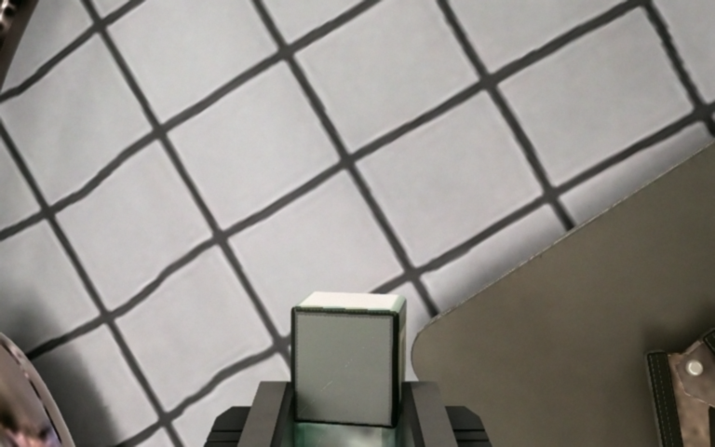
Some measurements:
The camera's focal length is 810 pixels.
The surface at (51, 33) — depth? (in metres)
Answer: 0.255 metres.
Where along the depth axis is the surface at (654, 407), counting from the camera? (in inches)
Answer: 8.4 inches.
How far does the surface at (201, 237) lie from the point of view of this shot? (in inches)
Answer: 10.0 inches.
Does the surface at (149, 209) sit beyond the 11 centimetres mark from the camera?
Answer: Yes.
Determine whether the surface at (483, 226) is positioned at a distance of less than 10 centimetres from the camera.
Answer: No.
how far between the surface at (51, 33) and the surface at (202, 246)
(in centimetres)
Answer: 8.2 centimetres.
